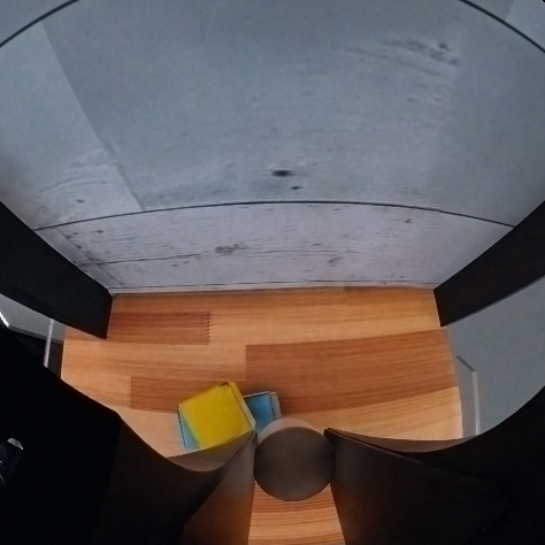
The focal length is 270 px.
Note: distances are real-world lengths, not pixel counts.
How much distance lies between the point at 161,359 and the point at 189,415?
0.359 feet

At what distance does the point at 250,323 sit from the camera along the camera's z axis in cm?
22.8

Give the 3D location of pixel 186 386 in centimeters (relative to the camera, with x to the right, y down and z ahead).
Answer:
(-7.2, 9.6, 20.4)

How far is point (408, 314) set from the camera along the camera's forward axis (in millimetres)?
233

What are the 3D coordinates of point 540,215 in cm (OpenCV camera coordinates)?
(16.8, -3.7, 10.6)

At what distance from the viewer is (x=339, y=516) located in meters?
0.06

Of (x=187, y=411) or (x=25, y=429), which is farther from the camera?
(x=187, y=411)

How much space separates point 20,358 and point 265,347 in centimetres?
21.7

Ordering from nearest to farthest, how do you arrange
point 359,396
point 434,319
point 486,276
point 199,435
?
point 199,435 < point 486,276 < point 359,396 < point 434,319

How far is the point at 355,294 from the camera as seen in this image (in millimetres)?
240

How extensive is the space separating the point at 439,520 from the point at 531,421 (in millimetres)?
23

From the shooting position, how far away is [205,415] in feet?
0.39

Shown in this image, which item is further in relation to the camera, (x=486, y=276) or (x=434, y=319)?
(x=434, y=319)

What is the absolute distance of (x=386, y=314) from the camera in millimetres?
233

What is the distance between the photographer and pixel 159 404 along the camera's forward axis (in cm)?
19.7

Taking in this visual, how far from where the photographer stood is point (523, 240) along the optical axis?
0.12 meters

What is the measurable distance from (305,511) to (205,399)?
15.3 centimetres
